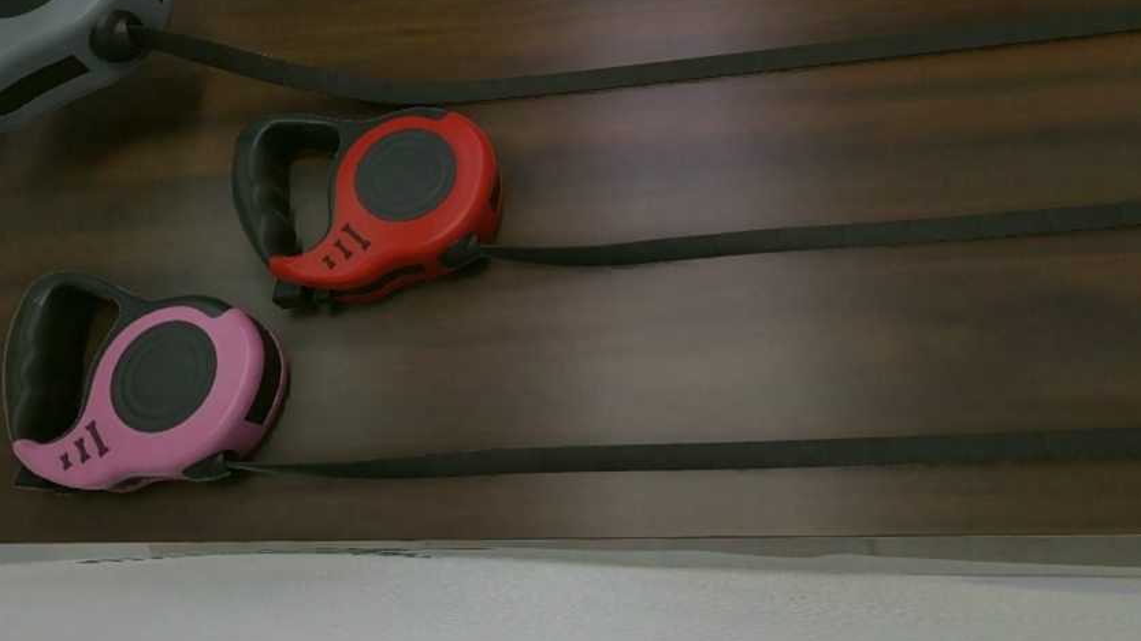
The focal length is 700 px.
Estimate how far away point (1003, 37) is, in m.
0.313
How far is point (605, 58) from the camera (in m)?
0.345
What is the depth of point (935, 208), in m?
0.291
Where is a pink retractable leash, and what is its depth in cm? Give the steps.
Location: (153, 379)
Opposite edges: (2, 371), (273, 418)
Apparent size = √((273 − 2)² + (418 − 371)²) = 275 px
Actual size ≈ 11.8 cm
Distance from the camera = focal length × actual size ÷ apparent size = 700 × 11.8 ÷ 275 = 30.0 cm
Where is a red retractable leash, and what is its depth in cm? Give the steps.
Location: (448, 186)
Opposite edges: (236, 215), (503, 191)
Apparent size = √((503 − 236)² + (215 − 191)²) = 268 px
Actual size ≈ 11.8 cm
Distance from the camera = focal length × actual size ÷ apparent size = 700 × 11.8 ÷ 268 = 30.8 cm
